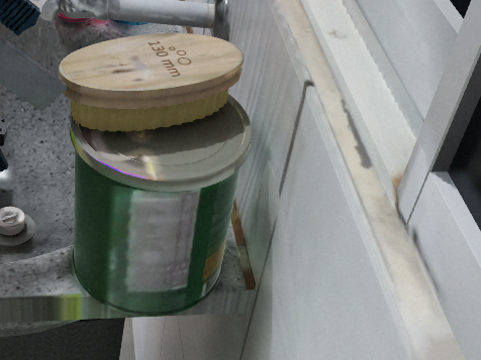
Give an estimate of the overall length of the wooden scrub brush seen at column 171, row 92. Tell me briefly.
Somewhere around 12.8 cm.
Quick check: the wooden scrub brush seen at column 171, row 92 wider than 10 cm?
Nope
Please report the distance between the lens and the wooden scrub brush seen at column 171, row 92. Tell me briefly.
Close to 52.6 cm.
